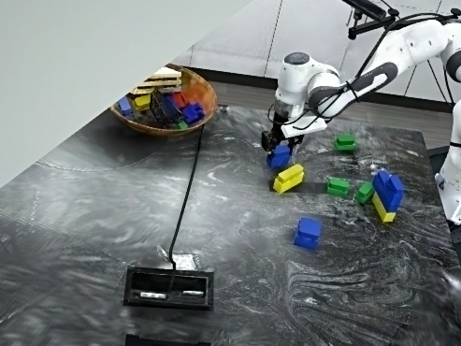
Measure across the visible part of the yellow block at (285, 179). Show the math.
Actual span ≈ 10.2 cm
Endpoints: (273, 187), (302, 170)
Span in pixels = √((302 - 273)² + (187 - 170)²) = 34 px
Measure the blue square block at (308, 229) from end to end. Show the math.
Actual span ≈ 7.9 cm
Endpoints: (304, 247), (311, 219)
Span in pixels = √((311 - 304)² + (247 - 219)²) = 29 px
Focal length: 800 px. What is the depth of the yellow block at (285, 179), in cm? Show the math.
Distance = focal length × actual span / span in pixels = 800 × 10.2 / 34 = 240.0 cm
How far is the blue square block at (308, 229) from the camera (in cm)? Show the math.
Distance = focal length × actual span / span in pixels = 800 × 7.9 / 29 = 217.9 cm
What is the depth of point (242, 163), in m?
2.439
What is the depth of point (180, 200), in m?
2.262
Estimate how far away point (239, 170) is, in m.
2.411
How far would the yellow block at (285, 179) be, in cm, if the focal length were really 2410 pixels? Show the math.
Distance = focal length × actual span / span in pixels = 2410 × 10.2 / 34 = 723.0 cm
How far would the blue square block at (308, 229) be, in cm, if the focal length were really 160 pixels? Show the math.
Distance = focal length × actual span / span in pixels = 160 × 7.9 / 29 = 43.6 cm
